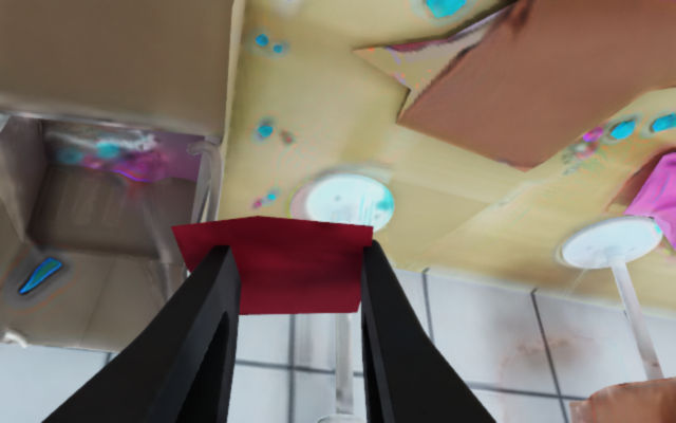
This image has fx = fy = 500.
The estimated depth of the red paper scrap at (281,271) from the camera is 112 millimeters.
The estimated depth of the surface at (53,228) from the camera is 224 millimeters.
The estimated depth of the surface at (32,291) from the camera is 210 millimeters.
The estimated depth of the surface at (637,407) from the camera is 255 millimeters.
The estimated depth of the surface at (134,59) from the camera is 115 millimeters.
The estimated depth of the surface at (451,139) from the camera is 252 millimeters.
